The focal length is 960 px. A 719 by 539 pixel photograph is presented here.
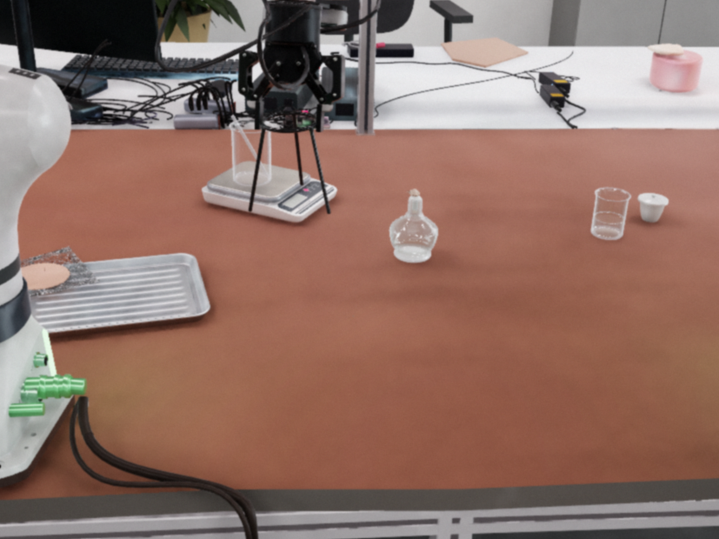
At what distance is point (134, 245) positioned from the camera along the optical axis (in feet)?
4.991

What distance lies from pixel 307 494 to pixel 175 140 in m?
1.115

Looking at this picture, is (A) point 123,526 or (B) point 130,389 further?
(B) point 130,389

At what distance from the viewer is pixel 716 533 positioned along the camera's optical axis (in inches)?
79.07

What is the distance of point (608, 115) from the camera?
219.9cm

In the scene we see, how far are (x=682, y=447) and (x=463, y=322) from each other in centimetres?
35.3

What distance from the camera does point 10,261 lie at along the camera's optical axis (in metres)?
1.015

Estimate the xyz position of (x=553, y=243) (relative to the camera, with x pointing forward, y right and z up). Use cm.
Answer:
(156.7, 31.7, 4.2)

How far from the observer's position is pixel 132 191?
171.6cm

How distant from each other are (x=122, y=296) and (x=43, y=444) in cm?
36.5

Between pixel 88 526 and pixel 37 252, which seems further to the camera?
pixel 37 252

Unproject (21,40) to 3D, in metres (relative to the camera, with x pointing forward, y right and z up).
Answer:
(2.149, -0.752, 0.510)

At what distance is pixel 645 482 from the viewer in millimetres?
1039

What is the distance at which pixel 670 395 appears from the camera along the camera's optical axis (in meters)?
1.185

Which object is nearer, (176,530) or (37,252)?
(176,530)

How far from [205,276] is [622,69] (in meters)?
1.561

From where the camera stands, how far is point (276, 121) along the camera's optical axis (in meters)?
2.044
